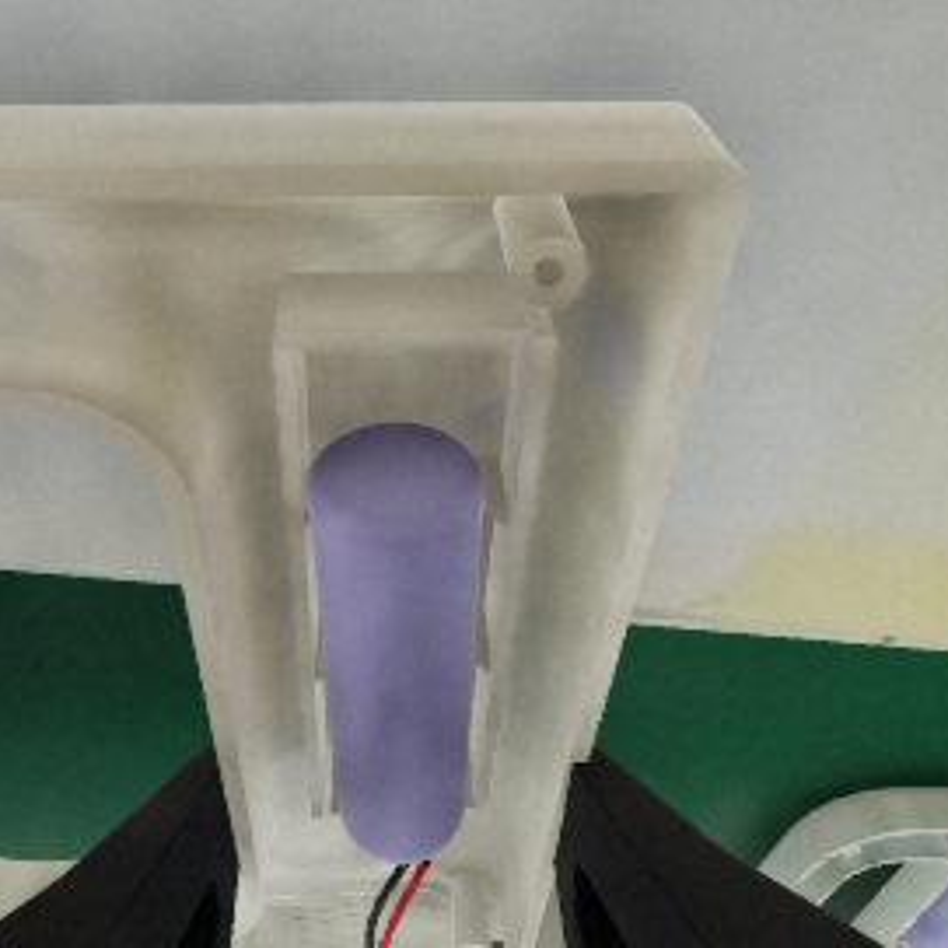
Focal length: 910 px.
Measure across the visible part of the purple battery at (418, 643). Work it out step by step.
Physical size ≈ 1.4 cm
Opposite edges: (321, 643), (474, 643)
Apparent size = 474 - 321 = 153 px
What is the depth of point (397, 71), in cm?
8.9
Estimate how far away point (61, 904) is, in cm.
6.6
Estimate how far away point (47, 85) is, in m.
0.09
